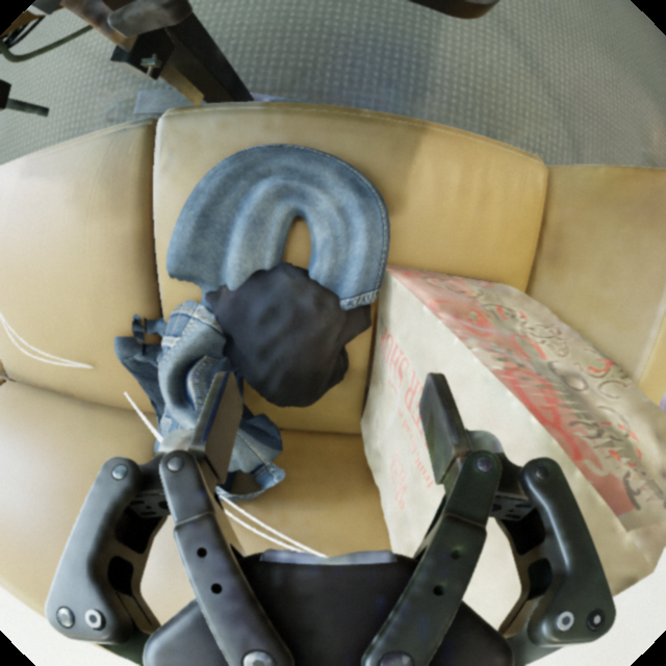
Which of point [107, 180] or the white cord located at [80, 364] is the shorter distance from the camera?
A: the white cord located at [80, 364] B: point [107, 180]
B
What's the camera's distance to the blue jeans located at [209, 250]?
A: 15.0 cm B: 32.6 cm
B
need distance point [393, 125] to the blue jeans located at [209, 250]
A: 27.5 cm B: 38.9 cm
A
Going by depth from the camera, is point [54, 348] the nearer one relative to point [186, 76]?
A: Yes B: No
B
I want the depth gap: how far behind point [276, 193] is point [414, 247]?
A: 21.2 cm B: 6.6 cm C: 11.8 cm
B
